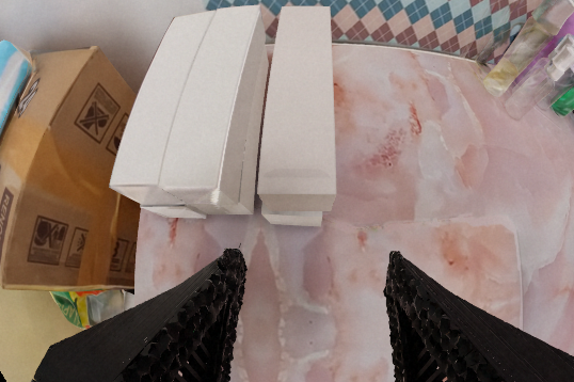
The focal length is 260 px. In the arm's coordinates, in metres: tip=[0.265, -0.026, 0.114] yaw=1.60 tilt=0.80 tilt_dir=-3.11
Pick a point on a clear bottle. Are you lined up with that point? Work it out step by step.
Clear bottle: pixel (505, 75)
Going straight down, the gripper lands at: (314, 265)
Error right in the picture ≈ 0.211 m
Error up in the picture ≈ 0.195 m
Picture right, in the arm's axes = (cos(yaw), sin(yaw)) = (cos(1.60), sin(1.60)) = (-0.029, 1.000)
Picture up, in the arm's axes = (-sin(yaw), cos(yaw)) = (-1.000, -0.029)
Move = error right · picture right + error up · picture up = 0.211 · (-0.029, 1.000) + 0.195 · (-1.000, -0.029) = (-0.201, 0.205) m
Goal = tip + move = (0.265, -0.026) + (-0.201, 0.205) = (0.064, 0.179) m
Distance to move = √((-0.201)² + 0.205²) = 0.287 m
Lined up (within 0.02 m)? 0.287 ≥ 0.02, so no
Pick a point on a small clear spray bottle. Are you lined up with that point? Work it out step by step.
Small clear spray bottle: pixel (516, 106)
Going straight down, the gripper lands at: (314, 265)
Error right in the picture ≈ 0.231 m
Error up in the picture ≈ 0.165 m
Picture right, in the arm's axes = (cos(yaw), sin(yaw)) = (cos(1.60), sin(1.60)) = (-0.029, 1.000)
Picture up, in the arm's axes = (-sin(yaw), cos(yaw)) = (-1.000, -0.029)
Move = error right · picture right + error up · picture up = 0.231 · (-0.029, 1.000) + 0.165 · (-1.000, -0.029) = (-0.172, 0.226) m
Goal = tip + move = (0.265, -0.026) + (-0.172, 0.226) = (0.093, 0.200) m
Distance to move = √((-0.172)² + 0.226²) = 0.284 m
Lined up (within 0.02 m)? 0.284 ≥ 0.02, so no
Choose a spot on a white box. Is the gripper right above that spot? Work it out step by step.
White box: pixel (306, 49)
Going straight down, the gripper lands at: (314, 265)
Error right in the picture ≈ -0.011 m
Error up in the picture ≈ 0.137 m
Picture right, in the arm's axes = (cos(yaw), sin(yaw)) = (cos(1.60), sin(1.60)) = (-0.029, 1.000)
Picture up, in the arm's axes = (-sin(yaw), cos(yaw)) = (-1.000, -0.029)
Move = error right · picture right + error up · picture up = -0.011 · (-0.029, 1.000) + 0.137 · (-1.000, -0.029) = (-0.137, -0.015) m
Goal = tip + move = (0.265, -0.026) + (-0.137, -0.015) = (0.128, -0.041) m
Distance to move = √((-0.137)² + (-0.015)²) = 0.138 m
Lined up (within 0.02 m)? 0.138 ≥ 0.02, so no
